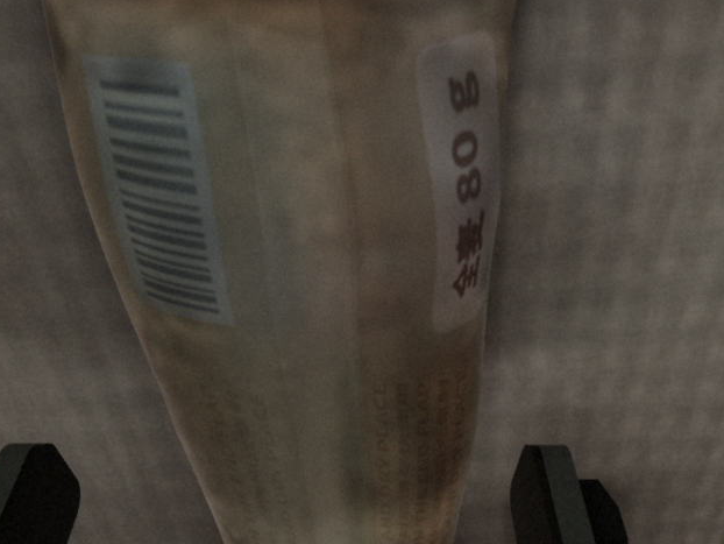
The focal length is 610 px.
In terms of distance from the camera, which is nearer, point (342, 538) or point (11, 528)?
point (11, 528)

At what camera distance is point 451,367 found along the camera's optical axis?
3.95 inches

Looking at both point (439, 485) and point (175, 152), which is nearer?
point (175, 152)

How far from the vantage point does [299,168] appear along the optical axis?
0.082 m

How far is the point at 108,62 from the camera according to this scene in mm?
84

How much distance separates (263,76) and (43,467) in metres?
0.078

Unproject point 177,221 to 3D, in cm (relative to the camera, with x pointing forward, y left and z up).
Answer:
(8.4, 2.6, 0.7)

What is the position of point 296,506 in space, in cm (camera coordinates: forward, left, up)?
(11.6, 1.3, -4.5)

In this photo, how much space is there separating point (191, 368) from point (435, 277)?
1.73 inches

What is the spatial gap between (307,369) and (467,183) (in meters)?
0.038

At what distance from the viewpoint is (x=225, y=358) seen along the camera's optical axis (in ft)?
0.319

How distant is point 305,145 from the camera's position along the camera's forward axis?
0.269 feet

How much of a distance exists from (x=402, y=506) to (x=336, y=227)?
0.062m

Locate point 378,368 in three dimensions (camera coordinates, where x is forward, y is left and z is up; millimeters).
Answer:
(97, -3, -15)

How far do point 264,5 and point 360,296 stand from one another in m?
0.042

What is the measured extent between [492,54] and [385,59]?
15 mm

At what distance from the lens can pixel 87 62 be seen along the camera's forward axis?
0.085 meters

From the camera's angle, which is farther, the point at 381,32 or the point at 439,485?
the point at 439,485

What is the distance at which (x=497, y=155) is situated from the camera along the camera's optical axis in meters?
0.088

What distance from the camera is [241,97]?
0.268ft

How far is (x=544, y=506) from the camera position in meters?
0.098
